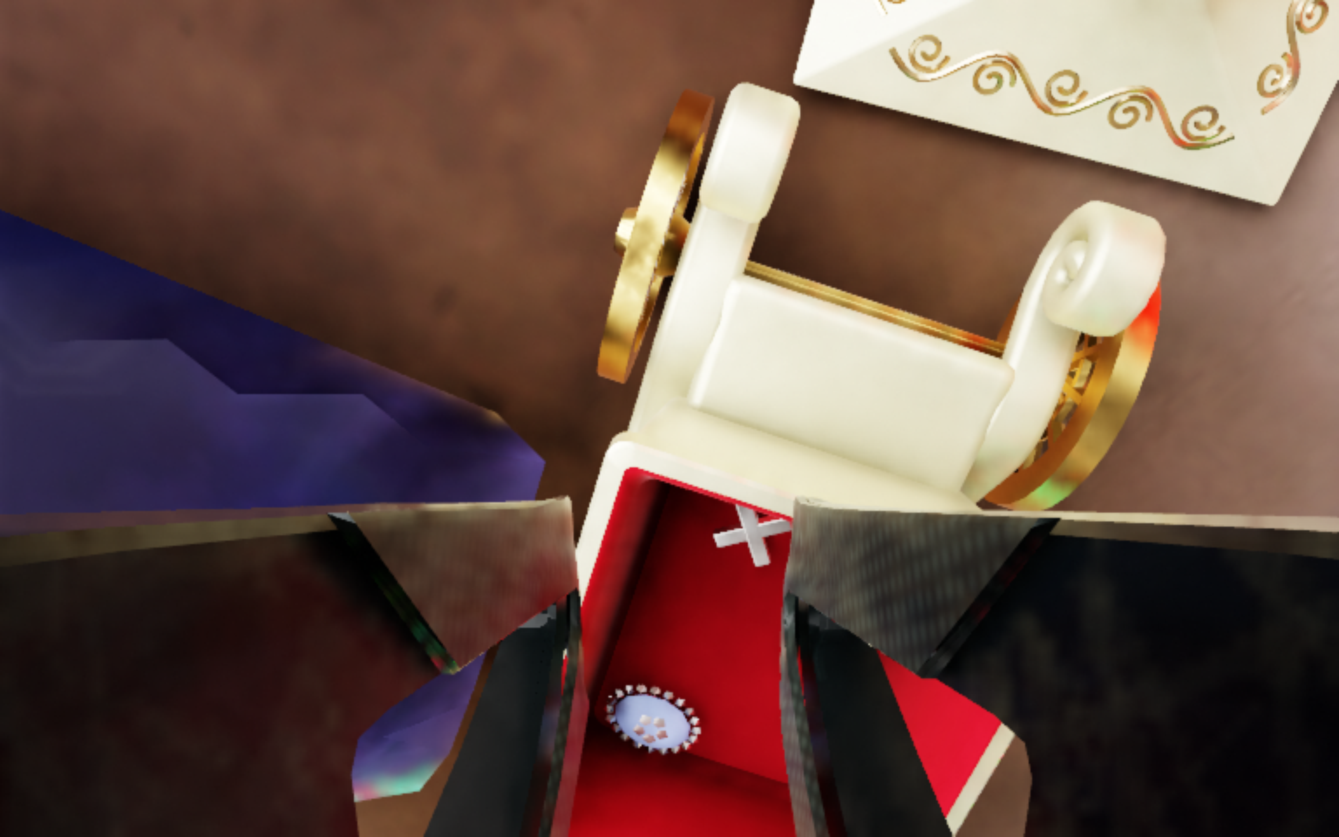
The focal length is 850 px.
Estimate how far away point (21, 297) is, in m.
0.142
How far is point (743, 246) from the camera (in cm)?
13.8
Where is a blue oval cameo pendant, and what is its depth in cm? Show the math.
Pixel: (640, 721)
Edge pixels: (606, 719), (688, 724)
Size in pixels = √((688 - 606)² + (724 - 719)²) = 82 px
True size ≈ 1.6 cm
Distance from the camera = focal length · true size / size in pixels = 850 · 1.6 / 82 = 16.6 cm
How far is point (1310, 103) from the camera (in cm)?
16.0
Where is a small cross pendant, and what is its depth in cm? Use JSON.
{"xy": [747, 529], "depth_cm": 15.1}
